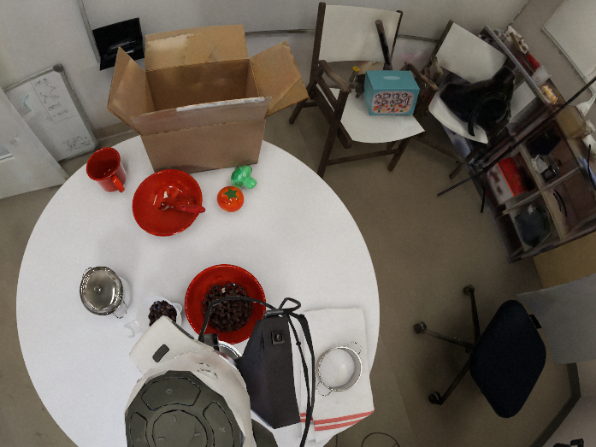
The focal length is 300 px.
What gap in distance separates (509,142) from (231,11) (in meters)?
1.721

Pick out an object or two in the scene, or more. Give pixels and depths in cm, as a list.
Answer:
- teal box (386,97): 126.6 cm
- armchair (360,32): 123.6 cm
- brown cardboard box (195,108): 46.6 cm
- red bowl (179,194): 67.0 cm
- black bag (487,114): 136.4 cm

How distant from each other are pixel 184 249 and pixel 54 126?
4.078 ft

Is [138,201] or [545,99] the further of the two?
[545,99]

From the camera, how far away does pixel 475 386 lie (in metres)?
1.380

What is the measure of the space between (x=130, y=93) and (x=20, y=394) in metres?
1.599

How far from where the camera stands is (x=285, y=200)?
2.388ft

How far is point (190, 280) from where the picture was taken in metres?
0.617

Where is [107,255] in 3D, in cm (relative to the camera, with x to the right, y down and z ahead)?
(-43.7, 7.3, 59.3)

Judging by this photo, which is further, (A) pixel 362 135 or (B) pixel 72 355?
(A) pixel 362 135

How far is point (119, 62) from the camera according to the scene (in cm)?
48.2

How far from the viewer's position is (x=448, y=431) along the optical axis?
1259 mm

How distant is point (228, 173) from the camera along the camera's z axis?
2.376 ft

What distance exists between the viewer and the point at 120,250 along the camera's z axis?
604mm

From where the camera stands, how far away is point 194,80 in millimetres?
669

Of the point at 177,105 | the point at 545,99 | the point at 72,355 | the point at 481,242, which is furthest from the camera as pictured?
the point at 481,242

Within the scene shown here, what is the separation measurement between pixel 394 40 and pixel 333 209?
1.150m

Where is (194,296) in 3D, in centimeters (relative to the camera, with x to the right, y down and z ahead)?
(-21.1, 14.8, 57.7)
